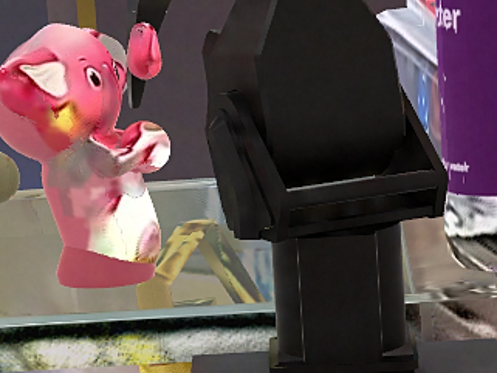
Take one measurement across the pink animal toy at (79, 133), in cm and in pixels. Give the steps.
Physical size ≈ 13.5 cm
Endpoints: (68, 25), (96, 287)
Size in pixels = √((96 − 68)² + (287 − 25)²) = 263 px
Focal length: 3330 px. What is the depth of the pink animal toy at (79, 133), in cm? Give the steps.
Distance = focal length × physical size / size in pixels = 3330 × 13.5 / 263 = 170.9 cm
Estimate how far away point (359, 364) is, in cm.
143.9
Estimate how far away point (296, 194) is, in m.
1.42
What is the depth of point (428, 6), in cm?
189.5
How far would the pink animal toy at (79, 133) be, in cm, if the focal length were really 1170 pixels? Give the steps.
Distance = focal length × physical size / size in pixels = 1170 × 13.5 / 263 = 60.1 cm
